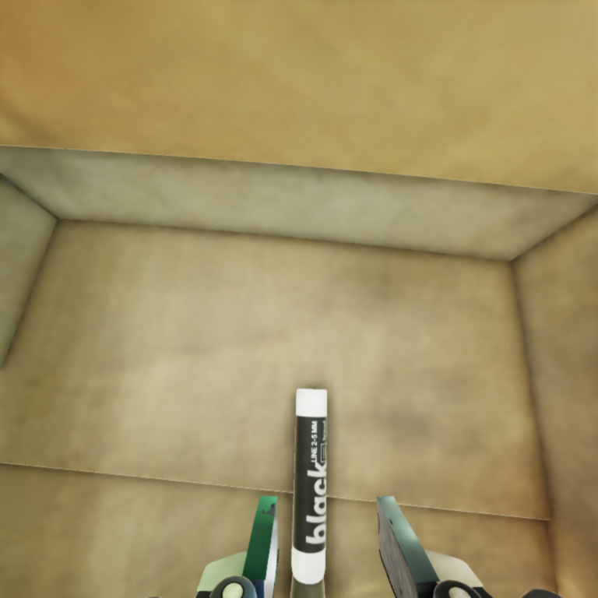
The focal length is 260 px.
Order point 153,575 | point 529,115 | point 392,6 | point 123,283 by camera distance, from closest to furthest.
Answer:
1. point 392,6
2. point 529,115
3. point 153,575
4. point 123,283

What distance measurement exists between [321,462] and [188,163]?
0.183 metres

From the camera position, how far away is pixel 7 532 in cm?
14.9

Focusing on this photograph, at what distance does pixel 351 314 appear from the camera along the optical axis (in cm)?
18.8

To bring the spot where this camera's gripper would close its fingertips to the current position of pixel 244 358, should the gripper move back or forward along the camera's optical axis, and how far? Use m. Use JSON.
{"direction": "forward", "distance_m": 0.070}

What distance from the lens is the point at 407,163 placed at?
0.399 feet

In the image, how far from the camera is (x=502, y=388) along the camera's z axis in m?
0.175

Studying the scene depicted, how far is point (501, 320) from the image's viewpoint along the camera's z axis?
18.9cm

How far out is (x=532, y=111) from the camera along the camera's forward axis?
96mm

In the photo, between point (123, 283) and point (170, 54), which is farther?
point (123, 283)

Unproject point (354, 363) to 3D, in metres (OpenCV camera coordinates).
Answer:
(0.037, 0.043, 0.178)

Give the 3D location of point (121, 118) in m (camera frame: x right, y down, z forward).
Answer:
(-0.076, -0.078, 0.114)

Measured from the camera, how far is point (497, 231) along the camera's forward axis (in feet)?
0.572

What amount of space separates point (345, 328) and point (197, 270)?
0.116 meters

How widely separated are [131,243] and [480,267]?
10.51 inches

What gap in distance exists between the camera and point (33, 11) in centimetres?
8.3

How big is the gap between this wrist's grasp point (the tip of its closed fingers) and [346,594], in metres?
0.081

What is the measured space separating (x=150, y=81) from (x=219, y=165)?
0.049 m

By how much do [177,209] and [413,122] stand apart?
0.154m

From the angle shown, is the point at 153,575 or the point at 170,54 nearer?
the point at 170,54

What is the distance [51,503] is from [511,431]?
28.1 cm

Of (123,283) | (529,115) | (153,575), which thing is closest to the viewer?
(529,115)

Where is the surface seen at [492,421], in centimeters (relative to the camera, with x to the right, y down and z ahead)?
(12.3, 7.8, 16.9)

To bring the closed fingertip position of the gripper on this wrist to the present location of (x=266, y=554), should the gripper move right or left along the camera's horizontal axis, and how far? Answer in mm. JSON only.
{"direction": "left", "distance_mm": 21}

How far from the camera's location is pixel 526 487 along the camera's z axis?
6.22 inches

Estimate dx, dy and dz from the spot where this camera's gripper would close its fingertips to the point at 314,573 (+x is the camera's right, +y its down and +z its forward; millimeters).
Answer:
(-4, 46, 24)

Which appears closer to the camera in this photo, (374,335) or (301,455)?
(301,455)
